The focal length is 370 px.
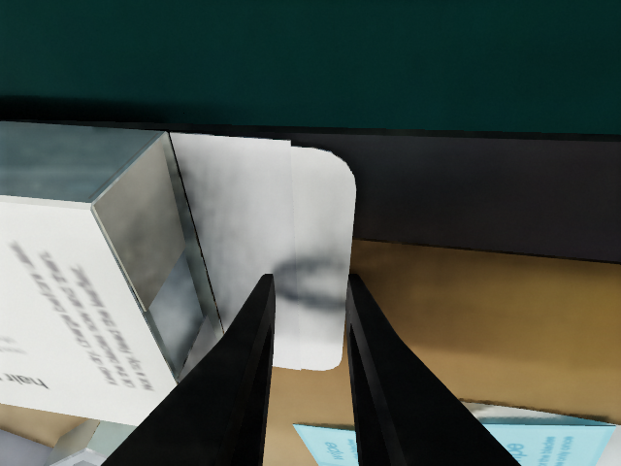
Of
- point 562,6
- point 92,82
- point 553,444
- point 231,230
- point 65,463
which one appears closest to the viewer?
point 562,6

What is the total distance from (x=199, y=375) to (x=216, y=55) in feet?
0.218

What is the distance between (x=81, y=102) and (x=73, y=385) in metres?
0.091

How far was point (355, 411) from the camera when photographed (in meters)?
0.102

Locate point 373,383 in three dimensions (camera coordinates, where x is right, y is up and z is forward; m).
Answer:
(0.013, -0.031, 0.076)

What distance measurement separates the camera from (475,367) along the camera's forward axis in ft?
0.450

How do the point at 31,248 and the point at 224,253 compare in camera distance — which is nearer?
the point at 31,248

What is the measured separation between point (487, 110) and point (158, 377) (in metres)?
0.111

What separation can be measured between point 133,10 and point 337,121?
4.8 cm

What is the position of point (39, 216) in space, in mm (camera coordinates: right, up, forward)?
(-52, 3, 70)

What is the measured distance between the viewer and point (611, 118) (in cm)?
7.6

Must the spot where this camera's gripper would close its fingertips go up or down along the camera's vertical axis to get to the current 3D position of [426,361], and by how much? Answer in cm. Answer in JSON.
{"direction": "down", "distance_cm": 3.2}

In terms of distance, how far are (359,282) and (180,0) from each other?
3.16 inches

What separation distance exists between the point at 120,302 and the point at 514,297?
10.8cm

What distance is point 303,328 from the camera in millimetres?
134

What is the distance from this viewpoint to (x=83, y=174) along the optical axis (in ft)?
0.245

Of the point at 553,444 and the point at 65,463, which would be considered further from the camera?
the point at 65,463

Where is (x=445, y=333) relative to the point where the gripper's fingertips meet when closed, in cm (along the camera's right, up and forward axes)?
(4.7, -1.7, 0.8)

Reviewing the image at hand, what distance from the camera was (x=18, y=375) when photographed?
122 millimetres

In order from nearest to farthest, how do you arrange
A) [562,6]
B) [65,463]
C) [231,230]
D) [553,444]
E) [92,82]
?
[562,6], [92,82], [231,230], [553,444], [65,463]

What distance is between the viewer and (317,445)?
0.671 feet

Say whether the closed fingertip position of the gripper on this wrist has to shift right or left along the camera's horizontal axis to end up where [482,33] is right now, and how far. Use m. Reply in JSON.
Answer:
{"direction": "right", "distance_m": 0.033}

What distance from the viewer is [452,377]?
0.144 metres

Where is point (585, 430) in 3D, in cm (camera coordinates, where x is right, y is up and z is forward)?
(10.9, -7.8, 14.6)

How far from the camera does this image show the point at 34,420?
0.262 metres

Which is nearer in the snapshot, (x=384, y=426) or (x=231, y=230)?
(x=384, y=426)

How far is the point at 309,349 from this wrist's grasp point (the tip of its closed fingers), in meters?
0.037
